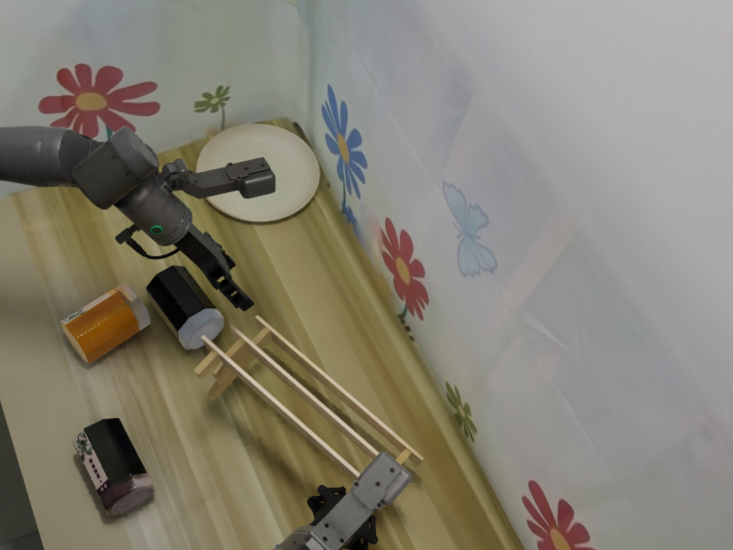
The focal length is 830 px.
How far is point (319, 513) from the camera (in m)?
0.941
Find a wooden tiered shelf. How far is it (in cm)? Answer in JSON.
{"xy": [235, 361], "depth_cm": 114.2}
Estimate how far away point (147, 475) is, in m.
1.116
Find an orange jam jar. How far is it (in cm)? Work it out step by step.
Location: (102, 337)
Edges: (72, 344), (129, 308)
Apparent span = √((129 - 72)² + (344 - 308)²) = 67 px
Physical span ≈ 10.5 cm
Distance from the camera = focal length × physical span / apparent span = 830 × 10.5 / 67 = 130.1 cm
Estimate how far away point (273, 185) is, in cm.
97.4
